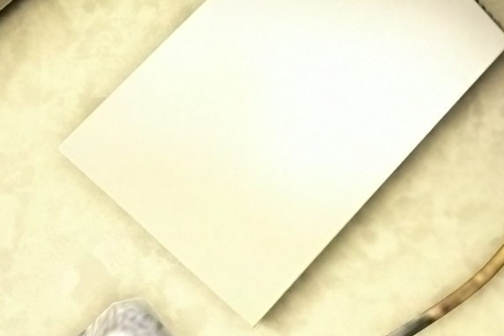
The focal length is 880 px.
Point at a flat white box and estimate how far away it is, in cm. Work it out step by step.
Pixel: (299, 48)
Edges: (203, 4), (382, 184)
Apparent span = √((382 - 203)² + (184 - 4)²) = 254 px
True span ≈ 8.5 cm
Depth = focal length × true span / apparent span = 880 × 8.5 / 254 = 29.4 cm
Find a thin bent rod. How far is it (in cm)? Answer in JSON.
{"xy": [404, 333], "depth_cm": 30.2}
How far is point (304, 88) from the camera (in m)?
0.291
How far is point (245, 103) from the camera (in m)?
0.290
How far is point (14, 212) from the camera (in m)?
0.307
